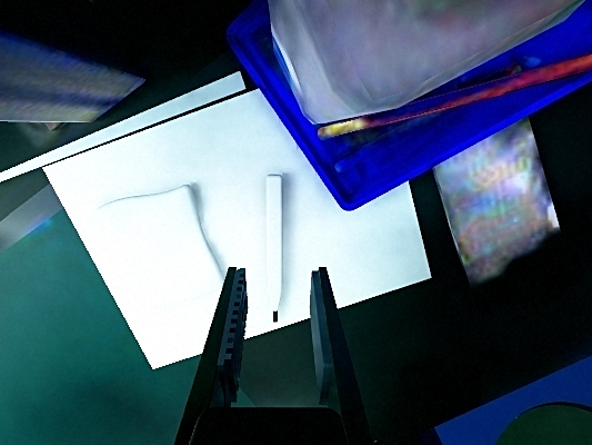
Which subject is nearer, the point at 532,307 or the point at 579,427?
the point at 579,427

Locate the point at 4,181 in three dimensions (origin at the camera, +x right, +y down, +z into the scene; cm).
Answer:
(-17.6, -2.5, 17.9)

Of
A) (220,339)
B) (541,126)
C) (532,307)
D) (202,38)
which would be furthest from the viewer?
(532,307)

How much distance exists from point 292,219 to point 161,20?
0.128 m

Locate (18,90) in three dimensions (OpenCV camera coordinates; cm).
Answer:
(-9.6, -4.6, 10.3)

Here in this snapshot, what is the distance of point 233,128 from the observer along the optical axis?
0.575ft

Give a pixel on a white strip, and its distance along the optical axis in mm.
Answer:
[151,115], 170 mm

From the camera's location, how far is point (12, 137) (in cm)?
17.2

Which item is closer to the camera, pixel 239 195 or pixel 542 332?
pixel 239 195

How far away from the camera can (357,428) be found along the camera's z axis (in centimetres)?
8.0

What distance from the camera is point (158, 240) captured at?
186 mm

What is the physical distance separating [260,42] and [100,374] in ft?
0.819

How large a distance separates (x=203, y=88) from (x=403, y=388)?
0.816 ft

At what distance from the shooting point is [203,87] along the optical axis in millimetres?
168

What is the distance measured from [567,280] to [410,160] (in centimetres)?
14.1

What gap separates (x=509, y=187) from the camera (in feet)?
0.626

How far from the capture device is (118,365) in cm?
22.2

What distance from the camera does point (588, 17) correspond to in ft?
0.420
